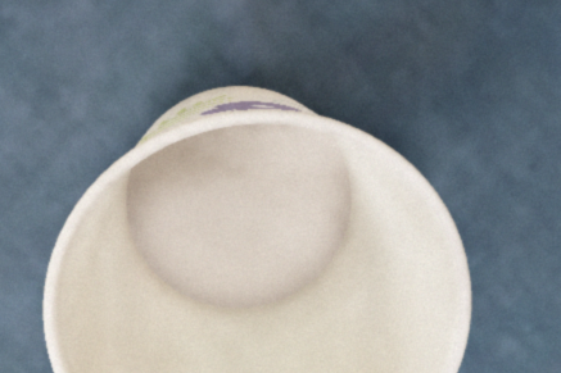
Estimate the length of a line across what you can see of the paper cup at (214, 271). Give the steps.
True span ≈ 7.4 cm
Edges: (64, 224), (464, 350)
Span in the image = √((464 - 64)² + (350 - 224)²) = 419 px
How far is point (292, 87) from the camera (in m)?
0.296
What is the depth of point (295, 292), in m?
0.304
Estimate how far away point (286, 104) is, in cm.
25.6
